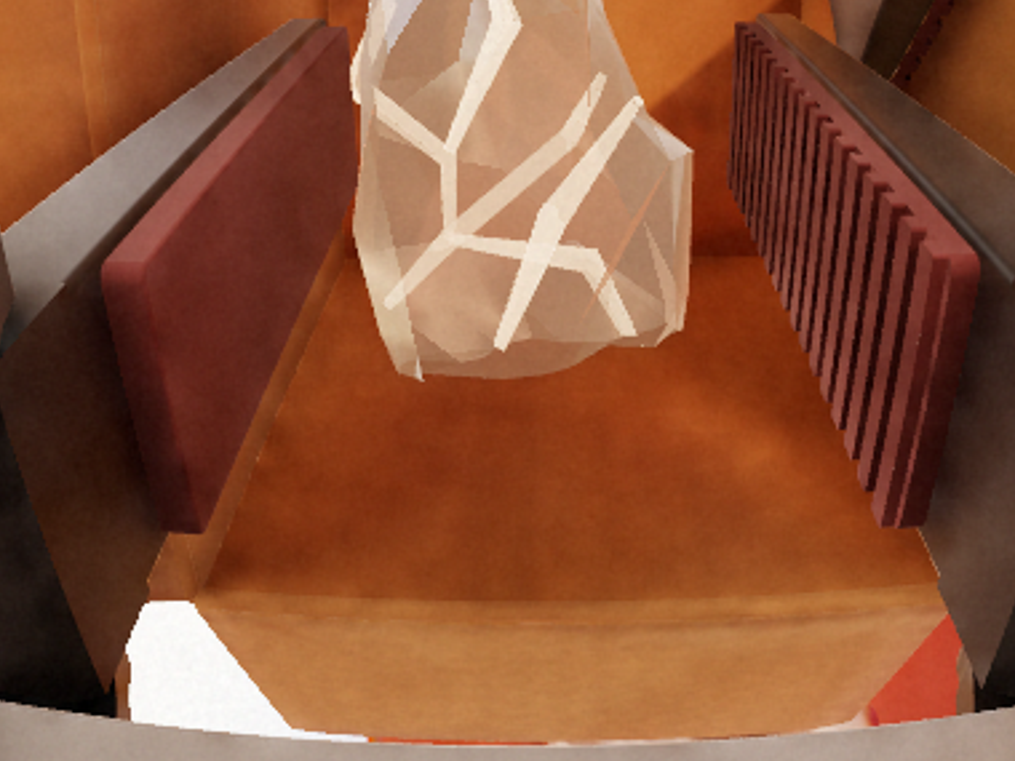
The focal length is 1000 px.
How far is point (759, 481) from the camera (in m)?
0.122
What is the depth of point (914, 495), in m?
0.064
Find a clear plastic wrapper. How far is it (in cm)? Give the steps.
Location: (484, 49)
Endpoints: (360, 125), (656, 120)
Size in pixels = √((656 − 360)² + (125 − 120)²) = 296 px
Physical size ≈ 4.7 cm
Depth = focal length × physical size / size in pixels = 1000 × 4.7 / 296 = 15.9 cm
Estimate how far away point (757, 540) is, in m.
0.111
